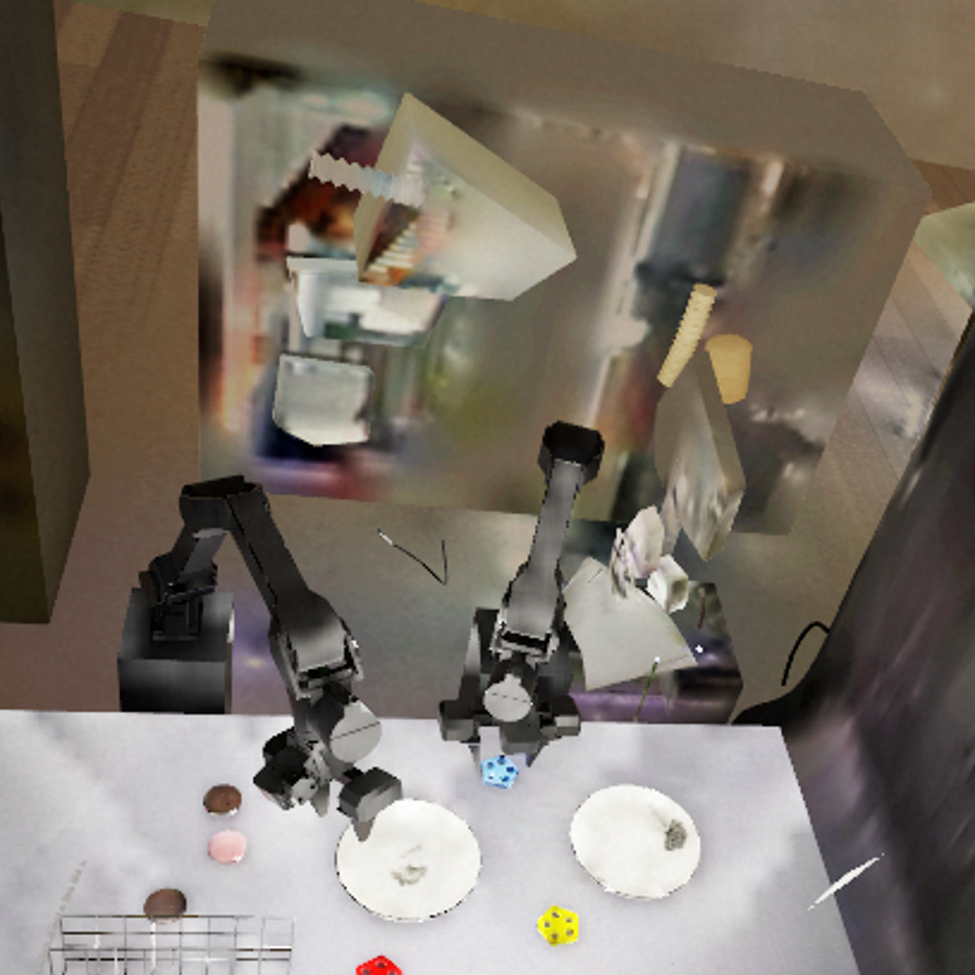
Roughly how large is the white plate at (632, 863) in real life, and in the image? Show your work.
Real size ≈ 17.6 cm
Edge pixels: (571, 842), (700, 842)
Size in the image = 700 - 571 = 129 px
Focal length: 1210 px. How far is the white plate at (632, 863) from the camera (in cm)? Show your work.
Depth = focal length × real size / size in the image = 1210 × 17.6 / 129 = 165.1 cm
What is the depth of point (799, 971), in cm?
155.8
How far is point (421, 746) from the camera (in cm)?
167.0
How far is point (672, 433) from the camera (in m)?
2.41
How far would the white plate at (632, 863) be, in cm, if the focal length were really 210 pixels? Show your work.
Depth = focal length × real size / size in the image = 210 × 17.6 / 129 = 28.7 cm
